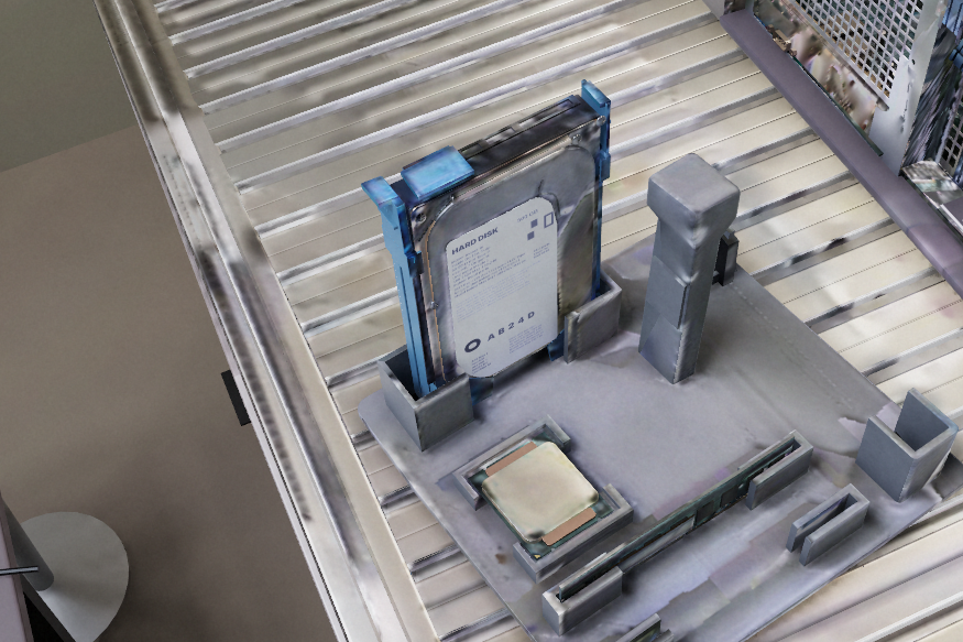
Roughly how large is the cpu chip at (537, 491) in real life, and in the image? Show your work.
Physical size ≈ 5.3 cm
Edge pixels: (507, 454), (575, 536)
Apparent size = √((575 - 507)² + (536 - 454)²) = 107 px
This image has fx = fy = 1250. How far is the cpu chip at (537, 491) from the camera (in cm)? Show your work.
Depth = focal length · physical size / apparent size = 1250 · 5.3 / 107 = 61.9 cm
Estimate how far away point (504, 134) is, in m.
0.54
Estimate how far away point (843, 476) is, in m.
0.59
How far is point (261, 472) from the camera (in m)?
1.41
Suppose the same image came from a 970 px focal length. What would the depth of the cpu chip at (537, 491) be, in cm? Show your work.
Depth = focal length · physical size / apparent size = 970 · 5.3 / 107 = 48.0 cm
